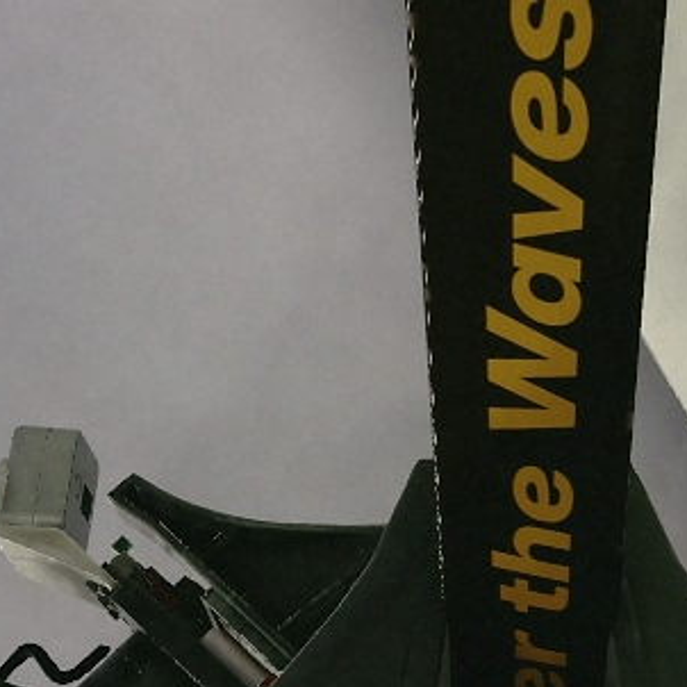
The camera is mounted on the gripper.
fingertip-to-point (679, 78) lateral offset: 6.8cm right
jaw tips to point (679, 78) forward along the approach axis: 41.6cm
